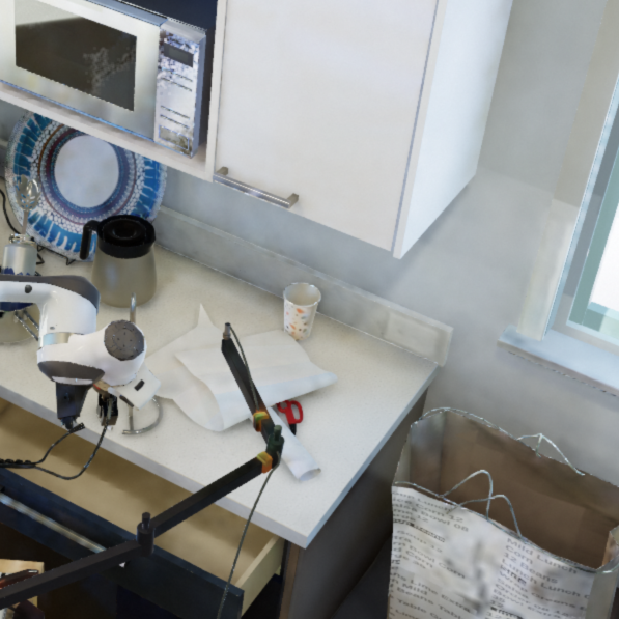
Which of these two is further from the camera: the patterned paper cup @ (297,320), the paper bag @ (540,565)?
the patterned paper cup

From the camera, how far is the steel jug @ (133,271)?
roughly 2.98 metres

How far back from the lens is the slotted metal pasta spoon @ (26,188)?
roughly 3.01 metres

What's the distance between the patterned paper cup @ (297,320) and the spot at pixel (578,532)?
roughly 0.77 metres

